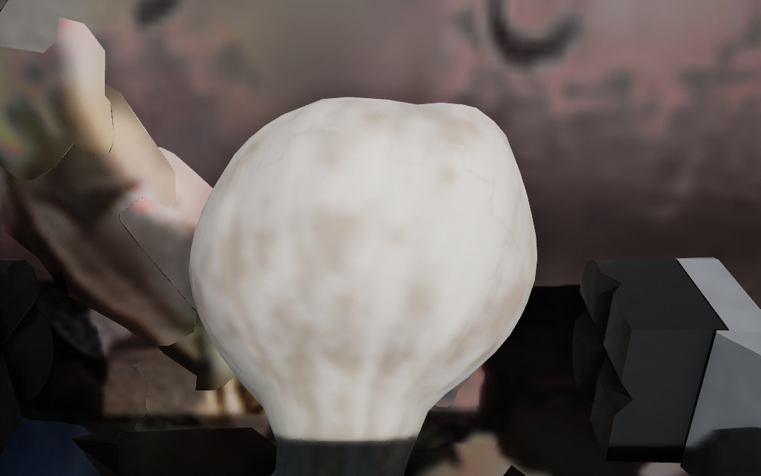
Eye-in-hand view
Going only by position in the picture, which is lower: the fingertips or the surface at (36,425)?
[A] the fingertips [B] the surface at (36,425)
B
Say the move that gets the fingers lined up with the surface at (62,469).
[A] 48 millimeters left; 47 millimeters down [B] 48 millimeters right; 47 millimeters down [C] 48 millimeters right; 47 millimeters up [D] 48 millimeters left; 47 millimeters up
A
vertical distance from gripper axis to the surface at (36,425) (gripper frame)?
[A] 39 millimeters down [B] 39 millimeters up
A
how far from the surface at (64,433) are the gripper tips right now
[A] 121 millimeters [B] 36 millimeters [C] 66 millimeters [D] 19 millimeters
C
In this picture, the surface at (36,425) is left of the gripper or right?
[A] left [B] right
A
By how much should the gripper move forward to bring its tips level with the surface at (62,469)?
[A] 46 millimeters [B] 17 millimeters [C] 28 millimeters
B
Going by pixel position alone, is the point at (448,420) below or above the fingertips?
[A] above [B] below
B
